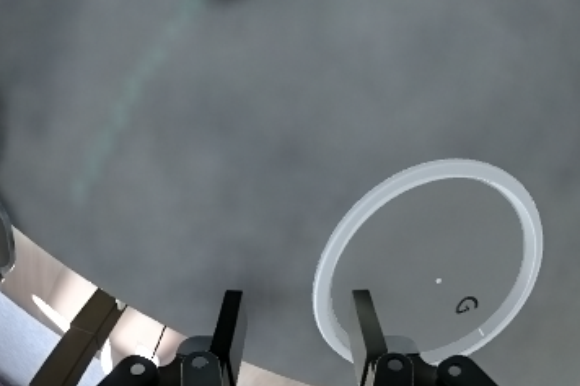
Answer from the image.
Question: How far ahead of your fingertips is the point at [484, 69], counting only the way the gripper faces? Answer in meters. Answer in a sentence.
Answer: Along where the gripper points, the separation between its tips and the point at [484, 69] is 0.006 m.

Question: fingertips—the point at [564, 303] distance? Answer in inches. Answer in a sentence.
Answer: From the fingertips, the distance to the point at [564, 303] comes to 6.9 in.

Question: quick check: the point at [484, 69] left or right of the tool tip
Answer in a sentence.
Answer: To grasp the point at [484, 69], the jaws have to slide right.

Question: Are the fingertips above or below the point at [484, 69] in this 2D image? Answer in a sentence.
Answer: The fingertips appear below the point at [484, 69] in the 2D image.

